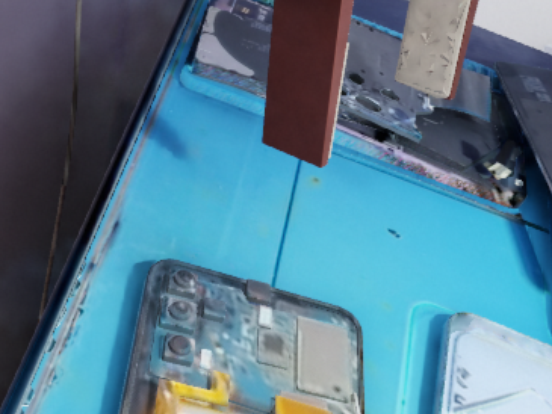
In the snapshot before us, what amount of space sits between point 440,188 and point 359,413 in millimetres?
140

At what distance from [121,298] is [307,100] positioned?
8.4 centimetres

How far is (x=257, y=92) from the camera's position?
413 mm

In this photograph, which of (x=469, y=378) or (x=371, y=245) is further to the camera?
(x=371, y=245)

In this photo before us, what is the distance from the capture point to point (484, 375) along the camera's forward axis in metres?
0.348

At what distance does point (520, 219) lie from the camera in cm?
42.3

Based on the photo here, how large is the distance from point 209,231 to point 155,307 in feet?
0.164

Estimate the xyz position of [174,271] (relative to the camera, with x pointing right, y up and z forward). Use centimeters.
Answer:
(-3.2, -2.0, 32.1)

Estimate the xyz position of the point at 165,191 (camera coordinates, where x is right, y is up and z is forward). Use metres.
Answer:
(-0.039, 0.006, 0.363)

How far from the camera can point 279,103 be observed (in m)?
0.321

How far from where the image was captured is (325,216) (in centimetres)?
38.3

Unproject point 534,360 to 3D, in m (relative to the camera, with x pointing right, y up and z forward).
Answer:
(0.090, -0.053, 0.362)

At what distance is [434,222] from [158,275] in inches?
5.05

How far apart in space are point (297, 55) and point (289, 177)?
0.090 meters

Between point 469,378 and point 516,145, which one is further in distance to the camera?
point 516,145

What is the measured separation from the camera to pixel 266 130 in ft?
1.078

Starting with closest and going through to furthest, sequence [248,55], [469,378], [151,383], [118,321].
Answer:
1. [151,383]
2. [118,321]
3. [469,378]
4. [248,55]

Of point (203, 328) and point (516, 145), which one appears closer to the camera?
point (203, 328)

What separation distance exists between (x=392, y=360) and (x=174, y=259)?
0.261ft

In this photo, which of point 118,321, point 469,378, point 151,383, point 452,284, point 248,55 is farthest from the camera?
point 248,55

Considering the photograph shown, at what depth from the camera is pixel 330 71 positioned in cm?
30.4

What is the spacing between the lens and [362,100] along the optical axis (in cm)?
42.3

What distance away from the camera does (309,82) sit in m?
0.311
